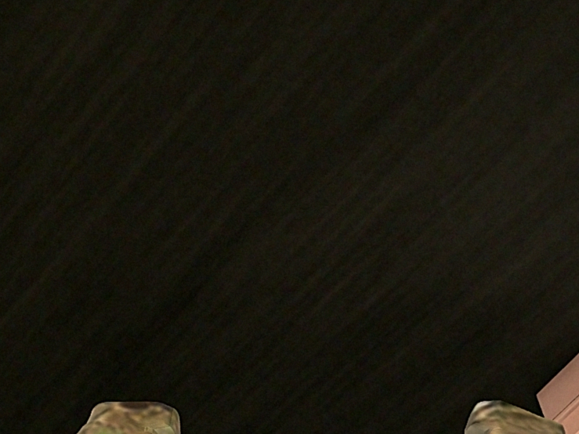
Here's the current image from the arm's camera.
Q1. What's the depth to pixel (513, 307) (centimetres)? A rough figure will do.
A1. 17 centimeters

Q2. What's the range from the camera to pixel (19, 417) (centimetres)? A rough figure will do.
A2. 19 centimeters

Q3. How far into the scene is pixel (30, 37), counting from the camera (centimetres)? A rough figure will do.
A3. 15 centimeters

